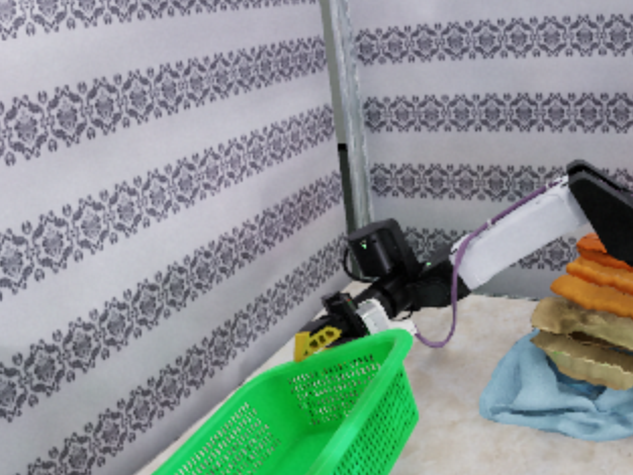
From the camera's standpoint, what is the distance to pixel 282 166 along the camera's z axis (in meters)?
1.032

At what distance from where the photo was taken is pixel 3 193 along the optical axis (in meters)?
0.564

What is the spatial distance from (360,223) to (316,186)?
0.150 metres

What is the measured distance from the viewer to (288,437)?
0.750 meters

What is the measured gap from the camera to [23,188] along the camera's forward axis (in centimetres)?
58.6

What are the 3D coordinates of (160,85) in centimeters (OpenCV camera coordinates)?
(-20.6, -20.2, 75.9)

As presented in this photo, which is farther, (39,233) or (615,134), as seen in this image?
(615,134)

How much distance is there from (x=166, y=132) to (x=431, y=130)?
548 mm

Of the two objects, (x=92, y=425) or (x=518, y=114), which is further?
(x=518, y=114)

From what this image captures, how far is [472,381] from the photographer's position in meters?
0.871

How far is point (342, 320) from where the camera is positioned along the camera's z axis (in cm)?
74.4

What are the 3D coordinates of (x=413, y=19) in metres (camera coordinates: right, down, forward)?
(0.187, -0.402, 1.054)

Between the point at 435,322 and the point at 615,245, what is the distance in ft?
1.475

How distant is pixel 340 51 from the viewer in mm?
1107

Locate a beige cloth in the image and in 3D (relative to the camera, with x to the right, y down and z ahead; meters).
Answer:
(569, 322), at (0.338, 0.115, 0.749)

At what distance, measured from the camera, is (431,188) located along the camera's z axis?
1166mm

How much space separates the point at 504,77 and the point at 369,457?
74.4 cm

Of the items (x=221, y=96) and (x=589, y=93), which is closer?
(x=221, y=96)
